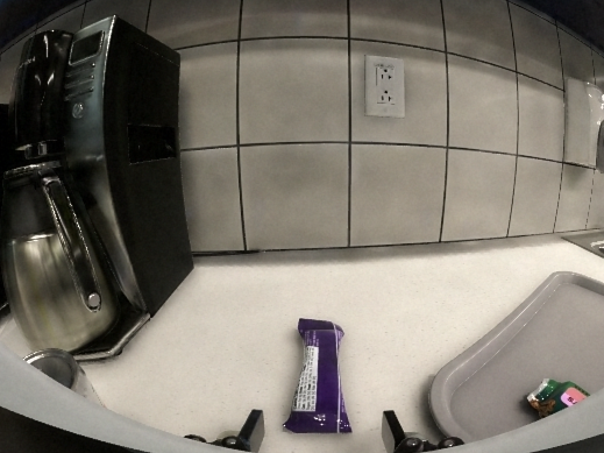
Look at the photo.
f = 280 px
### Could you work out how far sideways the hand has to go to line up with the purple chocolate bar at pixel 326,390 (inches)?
right by 0.1 inches

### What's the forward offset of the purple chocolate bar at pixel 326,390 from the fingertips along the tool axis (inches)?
1.2 inches

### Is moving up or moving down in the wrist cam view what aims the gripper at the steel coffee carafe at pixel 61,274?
up

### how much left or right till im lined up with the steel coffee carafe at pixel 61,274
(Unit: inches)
left by 10.1 inches

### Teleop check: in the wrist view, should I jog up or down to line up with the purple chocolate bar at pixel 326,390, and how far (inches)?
up by 0.3 inches

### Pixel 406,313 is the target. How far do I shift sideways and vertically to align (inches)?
right by 4.0 inches, up by 1.7 inches

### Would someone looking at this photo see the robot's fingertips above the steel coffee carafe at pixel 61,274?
no

